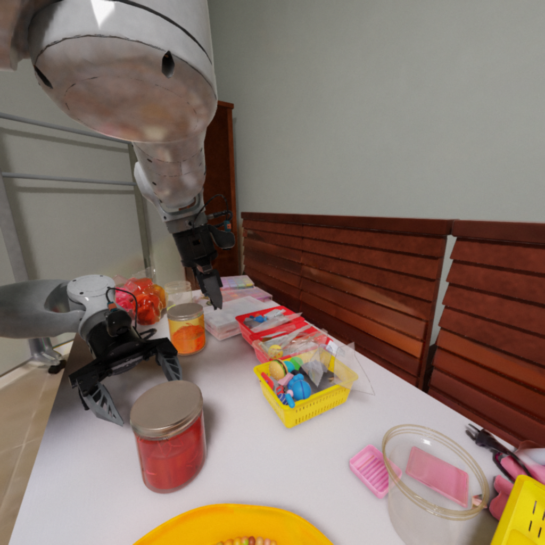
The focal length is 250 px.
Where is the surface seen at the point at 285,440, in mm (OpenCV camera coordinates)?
(20, 252, 379)

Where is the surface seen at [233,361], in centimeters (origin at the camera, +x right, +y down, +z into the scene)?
(-8.9, 20.2, 57.4)

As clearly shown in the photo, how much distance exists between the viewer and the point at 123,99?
143 millimetres

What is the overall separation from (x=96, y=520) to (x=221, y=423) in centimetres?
17.4

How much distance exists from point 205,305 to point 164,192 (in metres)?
0.593

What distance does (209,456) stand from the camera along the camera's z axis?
357 mm

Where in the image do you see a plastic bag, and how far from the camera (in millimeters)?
(314,363), 416 millimeters

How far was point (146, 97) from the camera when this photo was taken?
14.4 cm

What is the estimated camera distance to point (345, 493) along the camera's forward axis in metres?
0.310

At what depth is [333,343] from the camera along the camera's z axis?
49.4 centimetres

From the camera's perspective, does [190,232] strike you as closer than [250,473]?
No

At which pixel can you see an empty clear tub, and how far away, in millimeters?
(446, 474), 281 millimeters

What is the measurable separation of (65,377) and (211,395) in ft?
1.052

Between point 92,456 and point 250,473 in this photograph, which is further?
point 92,456

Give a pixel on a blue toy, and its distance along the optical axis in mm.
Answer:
(299,389), 384 mm

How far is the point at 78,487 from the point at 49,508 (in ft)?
0.092

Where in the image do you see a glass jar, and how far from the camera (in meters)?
(167, 454), 0.292 meters

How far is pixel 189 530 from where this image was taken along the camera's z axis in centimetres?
25.1

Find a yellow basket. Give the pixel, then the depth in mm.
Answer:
(289, 415), 383 mm

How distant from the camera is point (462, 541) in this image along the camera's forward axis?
10.43 inches

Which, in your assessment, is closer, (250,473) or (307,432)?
(250,473)

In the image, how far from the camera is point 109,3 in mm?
114
